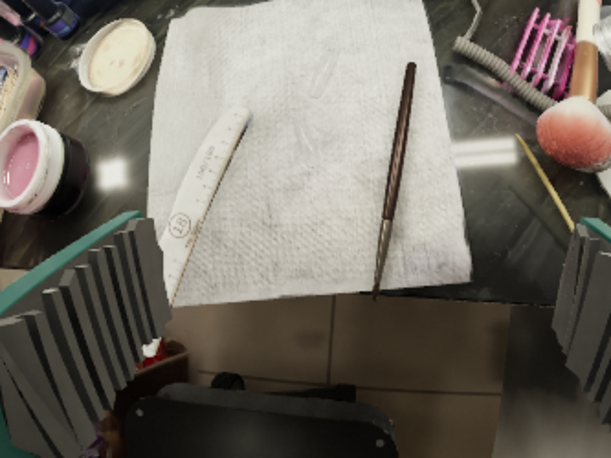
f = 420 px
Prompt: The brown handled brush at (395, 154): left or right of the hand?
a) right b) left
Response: a) right

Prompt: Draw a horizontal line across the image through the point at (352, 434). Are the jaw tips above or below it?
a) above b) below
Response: a) above

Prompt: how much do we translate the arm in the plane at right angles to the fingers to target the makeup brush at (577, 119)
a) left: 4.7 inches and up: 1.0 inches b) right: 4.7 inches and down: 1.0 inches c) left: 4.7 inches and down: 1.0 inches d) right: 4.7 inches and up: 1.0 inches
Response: d) right: 4.7 inches and up: 1.0 inches

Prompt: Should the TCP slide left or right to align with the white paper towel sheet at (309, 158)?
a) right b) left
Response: b) left

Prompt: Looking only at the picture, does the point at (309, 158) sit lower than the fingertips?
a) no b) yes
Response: a) no

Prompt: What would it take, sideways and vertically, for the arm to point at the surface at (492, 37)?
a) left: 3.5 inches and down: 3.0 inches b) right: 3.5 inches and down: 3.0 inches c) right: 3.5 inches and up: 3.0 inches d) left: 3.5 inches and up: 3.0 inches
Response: c) right: 3.5 inches and up: 3.0 inches

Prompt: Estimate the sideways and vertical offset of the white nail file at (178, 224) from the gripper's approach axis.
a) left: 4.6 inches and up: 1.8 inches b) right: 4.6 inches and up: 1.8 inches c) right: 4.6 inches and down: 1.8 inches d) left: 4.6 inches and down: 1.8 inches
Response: d) left: 4.6 inches and down: 1.8 inches

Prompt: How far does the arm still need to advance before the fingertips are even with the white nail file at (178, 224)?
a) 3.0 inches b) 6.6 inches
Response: b) 6.6 inches

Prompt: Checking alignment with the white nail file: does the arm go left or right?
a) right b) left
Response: b) left

